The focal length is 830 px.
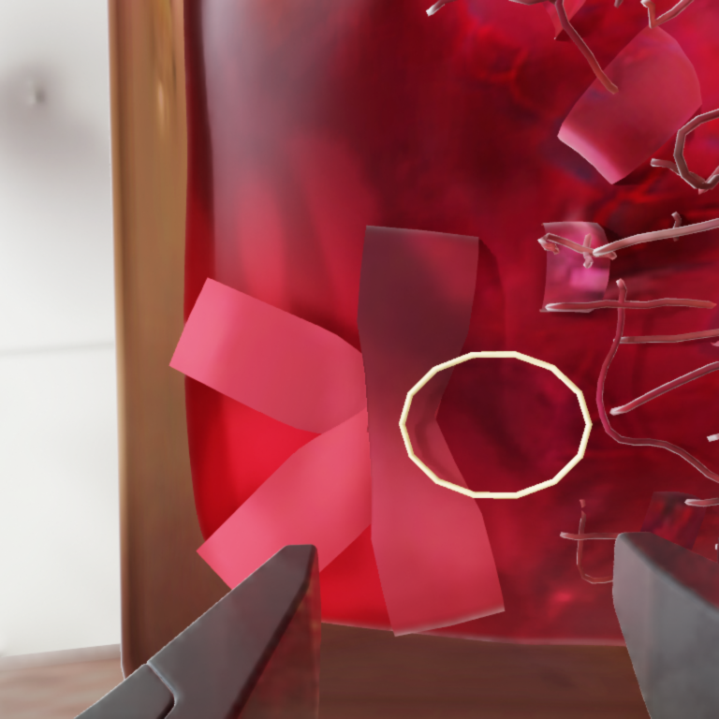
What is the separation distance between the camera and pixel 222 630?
0.259ft

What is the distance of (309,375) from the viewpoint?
0.142 meters

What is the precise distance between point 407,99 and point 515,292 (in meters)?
0.035

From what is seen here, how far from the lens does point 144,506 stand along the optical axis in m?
0.174

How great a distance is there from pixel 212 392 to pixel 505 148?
8.9cm

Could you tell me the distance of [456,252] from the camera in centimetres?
12.8

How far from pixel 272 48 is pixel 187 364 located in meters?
0.061

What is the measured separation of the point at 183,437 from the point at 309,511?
7.1 cm

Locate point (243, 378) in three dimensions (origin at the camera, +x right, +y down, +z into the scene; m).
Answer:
(-0.020, 0.003, 0.146)

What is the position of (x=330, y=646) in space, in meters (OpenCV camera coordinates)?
(-0.007, 0.069, 0.199)

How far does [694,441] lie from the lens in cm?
12.7

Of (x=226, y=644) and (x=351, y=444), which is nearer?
(x=226, y=644)

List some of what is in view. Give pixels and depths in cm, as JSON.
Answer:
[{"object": "red bow", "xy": [364, 436], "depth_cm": 13.8}]

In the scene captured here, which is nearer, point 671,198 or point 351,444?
point 671,198

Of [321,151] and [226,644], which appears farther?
[321,151]

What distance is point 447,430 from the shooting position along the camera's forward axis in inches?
5.83

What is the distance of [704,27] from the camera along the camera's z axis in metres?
0.108

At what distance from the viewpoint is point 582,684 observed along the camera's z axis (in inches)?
6.97
